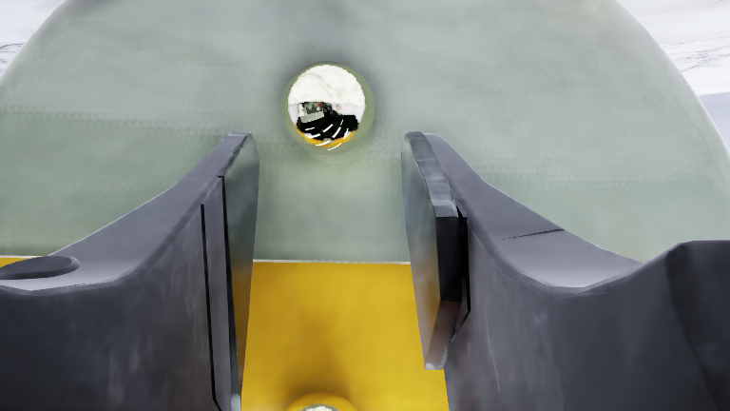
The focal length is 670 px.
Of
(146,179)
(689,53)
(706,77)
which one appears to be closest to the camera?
(146,179)

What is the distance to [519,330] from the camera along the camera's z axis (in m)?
0.072

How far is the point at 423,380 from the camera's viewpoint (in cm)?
16.6

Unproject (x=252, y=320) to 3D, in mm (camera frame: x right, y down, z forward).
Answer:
(-28, 29, 168)

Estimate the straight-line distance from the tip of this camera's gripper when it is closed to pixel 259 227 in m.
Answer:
0.041

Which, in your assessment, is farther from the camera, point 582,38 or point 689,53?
point 689,53

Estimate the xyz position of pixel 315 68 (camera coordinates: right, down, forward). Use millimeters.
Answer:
(-11, -31, 153)

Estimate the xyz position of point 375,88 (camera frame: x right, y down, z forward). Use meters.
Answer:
(0.003, -0.029, 0.169)

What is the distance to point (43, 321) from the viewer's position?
2.08 inches

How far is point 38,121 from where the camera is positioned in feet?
0.573

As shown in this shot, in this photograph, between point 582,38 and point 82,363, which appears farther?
point 582,38

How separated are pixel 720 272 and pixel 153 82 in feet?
0.523

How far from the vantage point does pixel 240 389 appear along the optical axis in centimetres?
12.8

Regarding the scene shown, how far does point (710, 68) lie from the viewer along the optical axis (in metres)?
0.362

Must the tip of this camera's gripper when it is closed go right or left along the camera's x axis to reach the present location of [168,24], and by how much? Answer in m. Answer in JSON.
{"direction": "left", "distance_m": 0.044}

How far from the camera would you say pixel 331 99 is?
0.489 feet

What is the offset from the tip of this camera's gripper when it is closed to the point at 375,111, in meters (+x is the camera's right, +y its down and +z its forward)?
(0.009, -0.006, 0.026)

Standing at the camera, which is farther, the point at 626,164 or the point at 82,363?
the point at 626,164

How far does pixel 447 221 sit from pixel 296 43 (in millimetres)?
92

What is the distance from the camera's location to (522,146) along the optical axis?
167mm

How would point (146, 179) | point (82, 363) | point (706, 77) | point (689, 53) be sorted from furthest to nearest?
point (706, 77) > point (689, 53) > point (146, 179) > point (82, 363)

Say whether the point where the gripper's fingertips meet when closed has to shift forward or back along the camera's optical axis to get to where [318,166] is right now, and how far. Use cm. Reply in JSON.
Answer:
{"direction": "forward", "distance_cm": 2.6}

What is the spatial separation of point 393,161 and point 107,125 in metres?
0.074

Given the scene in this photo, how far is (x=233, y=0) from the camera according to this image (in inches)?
6.79

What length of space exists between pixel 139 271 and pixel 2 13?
0.256 meters

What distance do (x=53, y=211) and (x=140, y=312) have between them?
11.2cm

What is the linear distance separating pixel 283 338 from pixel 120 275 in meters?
0.099
